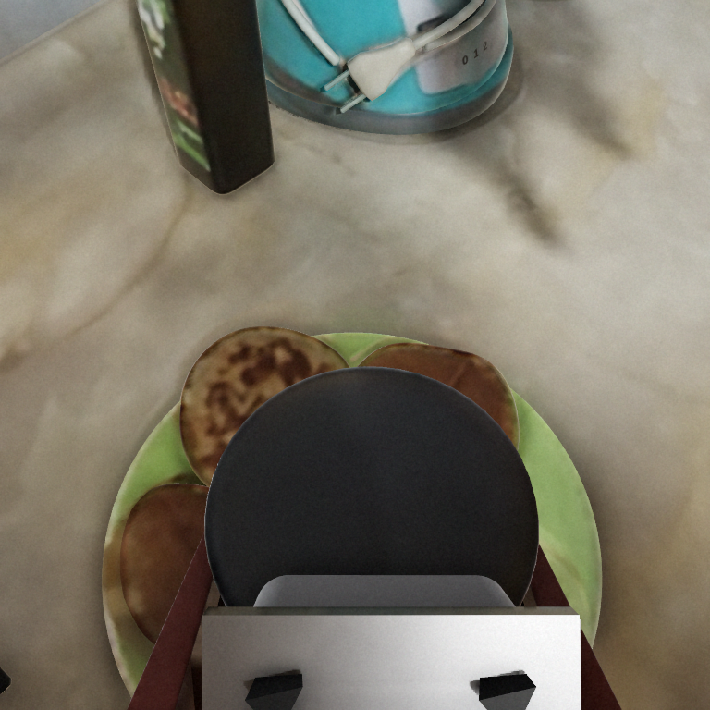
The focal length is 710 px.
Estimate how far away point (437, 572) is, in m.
0.100
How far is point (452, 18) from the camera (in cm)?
40.4
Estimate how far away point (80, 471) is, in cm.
32.7
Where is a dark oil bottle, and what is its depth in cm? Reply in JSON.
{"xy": [190, 36], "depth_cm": 33.8}
